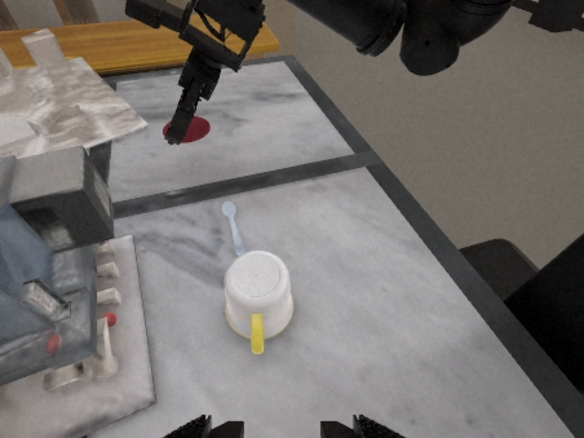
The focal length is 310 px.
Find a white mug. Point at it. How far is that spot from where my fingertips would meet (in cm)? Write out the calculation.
Where the fingertips would meet: pixel (282, 424), depth ≈ 17.2 cm
White mug: pixel (266, 312), depth ≈ 38.6 cm
Forward = object depth - fingertip depth = 38.6 - 17.2 = 21.4 cm
Right of the fingertips ≈ -1.8 cm
Down from the fingertips ≈ 0.5 cm
Straight-line distance = sqrt(forward^2 + right^2 + down^2) = sqrt(21.4^2 + (-1.8)^2 + 0.5^2) = 21.5 cm
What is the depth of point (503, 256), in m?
0.810
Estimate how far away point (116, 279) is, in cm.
48.6
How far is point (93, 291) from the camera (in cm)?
41.5
